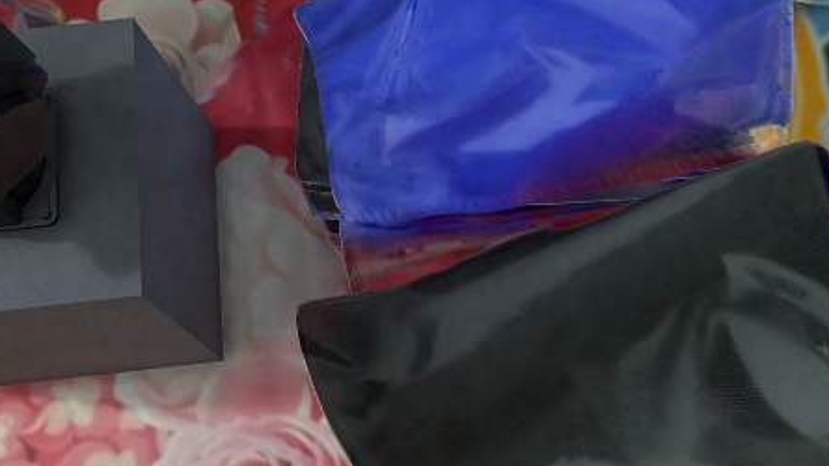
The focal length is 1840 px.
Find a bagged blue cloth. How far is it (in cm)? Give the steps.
Location: (693, 12)
Edge pixels: (320, 101), (791, 0)
Apparent size = sqrt((791 - 320)^2 + (101 - 0)^2) = 482 px
Actual size ≈ 23.7 cm
Distance = focal length * actual size / apparent size = 1840 * 23.7 / 482 = 90.5 cm
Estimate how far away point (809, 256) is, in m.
0.831
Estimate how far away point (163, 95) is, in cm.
96.1
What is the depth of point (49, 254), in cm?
87.4
